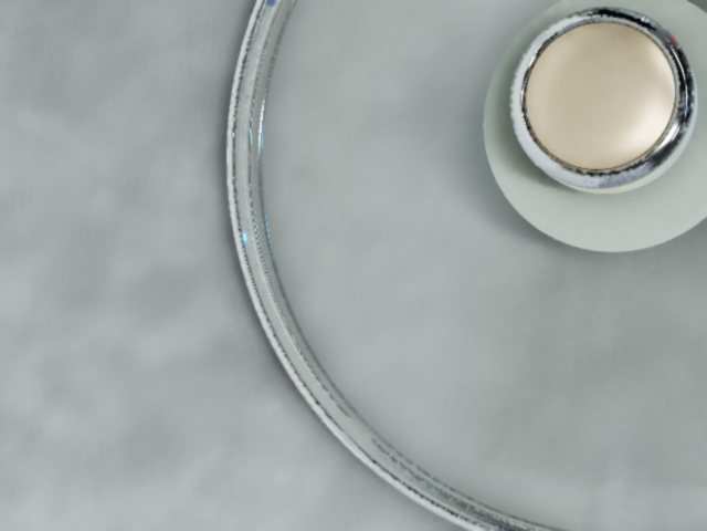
From the viewpoint of this photo, the surface at 597,154 is 41.5 centimeters away.
The vector from the surface at 177,446 to the surface at 99,375 has a length of 3.4 centimeters.
The segment joining the surface at 597,154 and the surface at 249,6 has a length of 14.6 centimeters.
The depth of the surface at 177,446 is 50.4 centimeters.
Relative to the camera, the surface at 16,159 sits at a depth of 53.3 centimeters.
The scene depth at the surface at 196,330 is 50.7 centimeters.
In this image, the depth of the surface at 223,28 is roughly 51.7 centimeters.
From the look of it, the surface at 249,6 is 51.6 centimeters from the camera.
